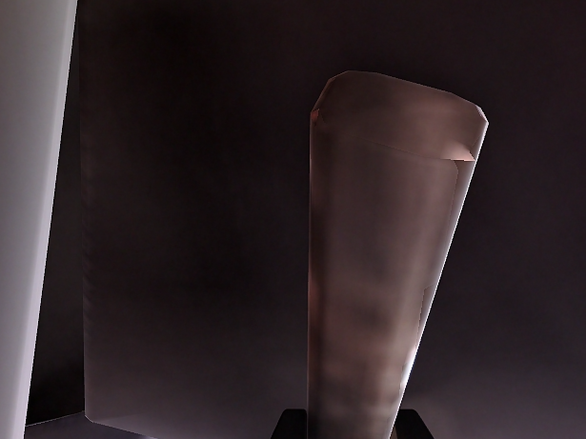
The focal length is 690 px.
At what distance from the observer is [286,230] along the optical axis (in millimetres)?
100

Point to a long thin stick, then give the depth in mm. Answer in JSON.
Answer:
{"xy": [360, 190], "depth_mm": 59}

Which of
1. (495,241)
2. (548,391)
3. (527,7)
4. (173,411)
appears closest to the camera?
(527,7)

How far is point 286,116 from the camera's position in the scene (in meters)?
0.082

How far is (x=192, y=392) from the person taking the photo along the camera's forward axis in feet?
0.483

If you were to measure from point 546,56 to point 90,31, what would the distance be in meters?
0.048

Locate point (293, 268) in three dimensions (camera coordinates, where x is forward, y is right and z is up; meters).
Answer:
(0.107, 0.000, -0.007)

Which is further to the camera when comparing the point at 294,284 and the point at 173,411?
the point at 173,411

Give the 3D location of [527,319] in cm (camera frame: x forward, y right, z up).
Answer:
(11.2, 3.8, -1.6)

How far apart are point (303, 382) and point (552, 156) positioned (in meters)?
0.074

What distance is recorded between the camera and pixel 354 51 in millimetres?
74

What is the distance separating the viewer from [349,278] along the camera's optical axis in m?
0.071

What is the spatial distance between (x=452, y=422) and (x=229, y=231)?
2.98 inches

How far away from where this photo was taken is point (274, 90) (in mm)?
79

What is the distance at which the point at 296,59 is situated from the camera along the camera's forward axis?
0.075 metres

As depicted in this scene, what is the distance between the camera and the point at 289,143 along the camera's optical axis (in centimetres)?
8.6

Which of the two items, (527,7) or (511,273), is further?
(511,273)
